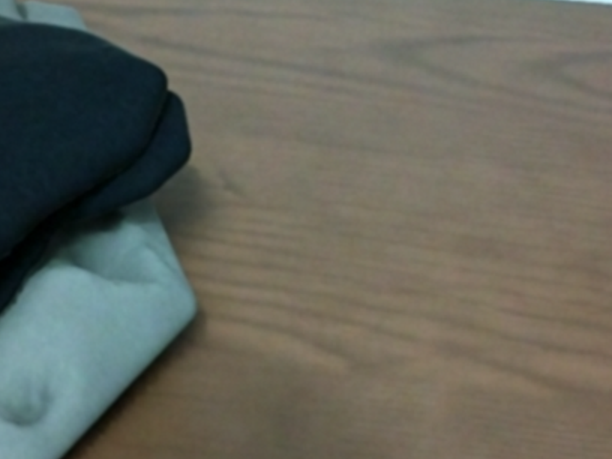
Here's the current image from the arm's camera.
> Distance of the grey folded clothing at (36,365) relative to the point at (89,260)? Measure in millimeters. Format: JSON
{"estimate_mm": 58}
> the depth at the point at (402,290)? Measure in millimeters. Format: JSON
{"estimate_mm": 351}
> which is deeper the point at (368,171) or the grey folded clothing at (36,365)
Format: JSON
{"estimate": "point at (368,171)"}
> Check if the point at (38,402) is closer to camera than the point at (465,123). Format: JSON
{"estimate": true}
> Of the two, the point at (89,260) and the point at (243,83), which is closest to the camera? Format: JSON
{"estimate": "point at (89,260)"}
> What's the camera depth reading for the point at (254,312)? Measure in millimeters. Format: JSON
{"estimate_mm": 338}
